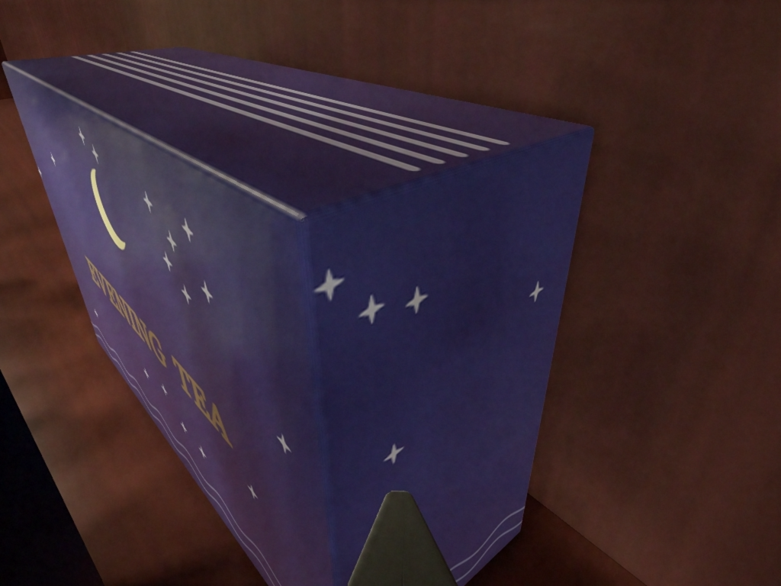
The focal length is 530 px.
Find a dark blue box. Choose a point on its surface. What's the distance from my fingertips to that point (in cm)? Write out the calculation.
Where the fingertips would meet: pixel (398, 515), depth ≈ 10.5 cm
Dark blue box: pixel (286, 359), depth ≈ 15.5 cm
Forward = object depth - fingertip depth = 15.5 - 10.5 = 5.0 cm
Right of the fingertips ≈ -3.2 cm
Down from the fingertips ≈ -2.4 cm
Straight-line distance = sqrt(forward^2 + right^2 + down^2) = sqrt(5.0^2 + (-3.2)^2 + (-2.4)^2) = 6.4 cm
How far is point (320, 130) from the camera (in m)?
0.188
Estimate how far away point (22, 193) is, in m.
0.803
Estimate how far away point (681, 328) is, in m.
0.220
